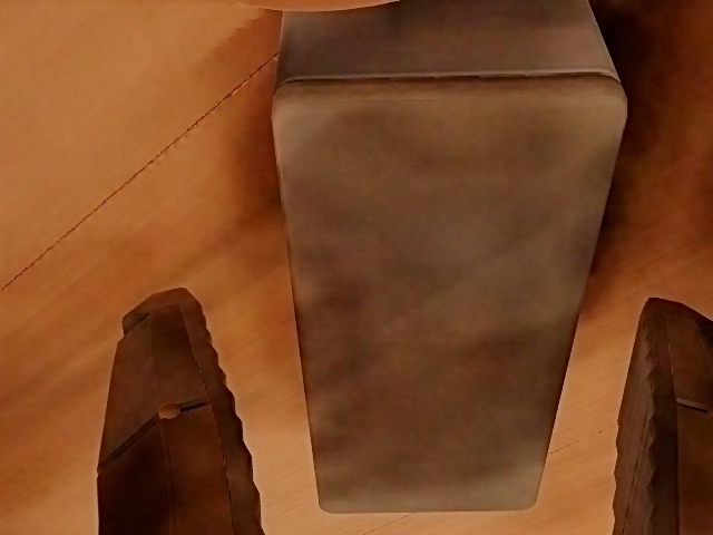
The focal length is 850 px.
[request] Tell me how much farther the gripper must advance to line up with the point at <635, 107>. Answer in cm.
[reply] 1.1 cm more.
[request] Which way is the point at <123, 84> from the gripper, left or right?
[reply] The answer is left.
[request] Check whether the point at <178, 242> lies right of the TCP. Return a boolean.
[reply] False
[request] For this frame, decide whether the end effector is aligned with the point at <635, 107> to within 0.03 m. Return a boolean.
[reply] False
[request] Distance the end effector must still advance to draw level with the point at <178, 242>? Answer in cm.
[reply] About 1.9 cm along the axis.
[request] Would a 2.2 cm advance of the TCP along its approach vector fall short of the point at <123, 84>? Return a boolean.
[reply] False
